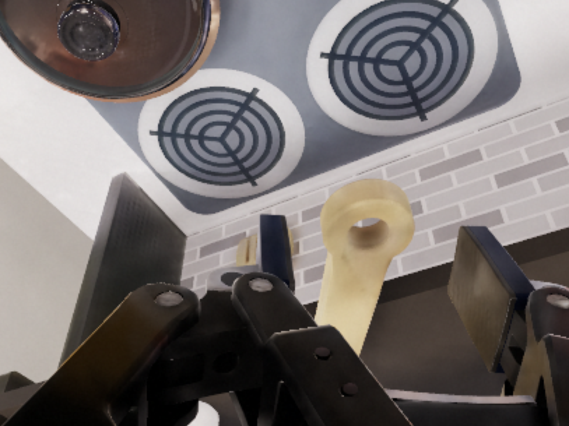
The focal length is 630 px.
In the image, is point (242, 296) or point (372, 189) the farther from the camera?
point (372, 189)

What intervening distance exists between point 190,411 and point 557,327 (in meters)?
0.07

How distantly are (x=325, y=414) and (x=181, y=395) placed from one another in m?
0.04

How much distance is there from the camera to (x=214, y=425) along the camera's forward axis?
11.13 inches

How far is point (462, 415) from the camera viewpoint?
0.10 m

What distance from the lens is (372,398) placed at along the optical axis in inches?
3.51

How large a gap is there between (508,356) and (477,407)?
1.65 inches

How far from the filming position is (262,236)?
152 millimetres

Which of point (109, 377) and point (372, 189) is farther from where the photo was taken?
point (372, 189)

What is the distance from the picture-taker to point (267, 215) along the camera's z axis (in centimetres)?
16.4

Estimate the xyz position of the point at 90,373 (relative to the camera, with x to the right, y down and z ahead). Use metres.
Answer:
(-0.030, 0.025, 0.096)

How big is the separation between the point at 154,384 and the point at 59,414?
1.29 inches

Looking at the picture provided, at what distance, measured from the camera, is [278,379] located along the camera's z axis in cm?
10.0

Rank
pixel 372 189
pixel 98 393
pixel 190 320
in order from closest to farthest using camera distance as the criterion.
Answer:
pixel 98 393, pixel 190 320, pixel 372 189

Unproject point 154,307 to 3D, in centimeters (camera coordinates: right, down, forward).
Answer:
(-2.4, 1.7, 11.4)

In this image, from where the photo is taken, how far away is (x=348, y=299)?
207mm

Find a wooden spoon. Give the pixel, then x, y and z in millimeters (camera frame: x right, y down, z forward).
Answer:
[361,284], at (25, 23, 202)

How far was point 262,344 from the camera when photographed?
0.11 meters
